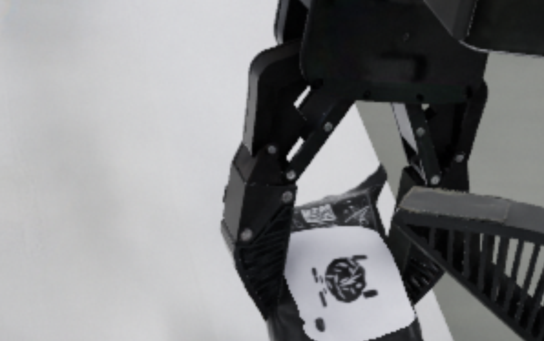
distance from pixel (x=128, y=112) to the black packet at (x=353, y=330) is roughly 26cm
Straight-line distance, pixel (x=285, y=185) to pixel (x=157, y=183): 19cm.
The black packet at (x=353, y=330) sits 55cm from the camera.
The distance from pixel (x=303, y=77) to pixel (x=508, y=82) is 184cm.
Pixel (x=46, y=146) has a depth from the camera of 72cm.
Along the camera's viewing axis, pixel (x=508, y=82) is 230cm out.
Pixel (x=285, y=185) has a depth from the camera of 54cm.
